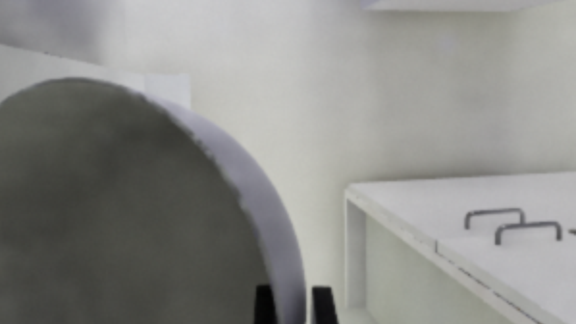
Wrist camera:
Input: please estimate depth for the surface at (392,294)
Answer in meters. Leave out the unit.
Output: 1.089
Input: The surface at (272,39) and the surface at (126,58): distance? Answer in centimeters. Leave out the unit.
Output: 34.5
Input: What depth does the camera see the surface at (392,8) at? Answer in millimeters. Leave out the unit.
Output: 1145
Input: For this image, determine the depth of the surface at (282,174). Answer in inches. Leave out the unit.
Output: 46.7
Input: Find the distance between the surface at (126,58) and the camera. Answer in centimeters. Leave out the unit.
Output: 107.4
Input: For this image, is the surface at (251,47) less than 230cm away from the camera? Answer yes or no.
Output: yes
